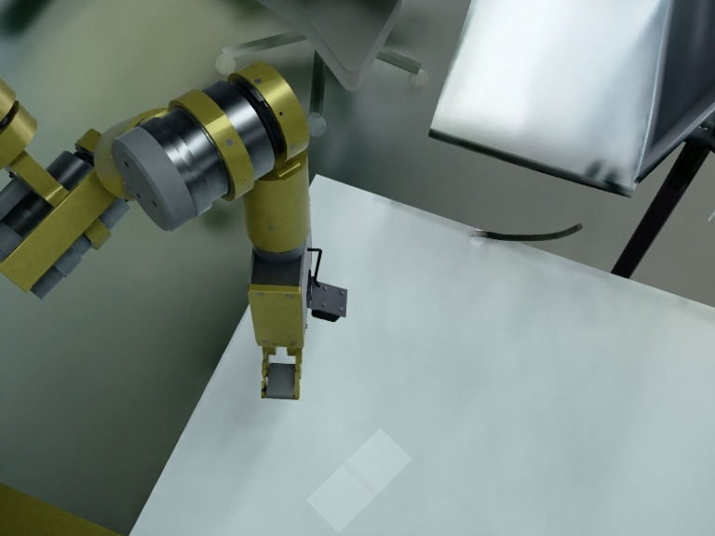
Question: From the camera's point of view, is the translucent rectangular strip at [378, 458] more than 200 centimetres away? (yes/no)
Answer: No

Question: From the camera's point of view, is the spot at [545, 284] more than 80 centimetres away? (yes/no)
Answer: Yes

Question: From the camera's point of view, is the spot at [337, 258] more than 210 centimetres away? (yes/no)
Answer: No

Question: From the camera's point of view, is the spot at [384, 391] more than 50 centimetres away? (yes/no)
Answer: Yes

Question: From the camera's point of view, is the spot at [534, 314] more than 200 centimetres away? (yes/no)
Answer: No

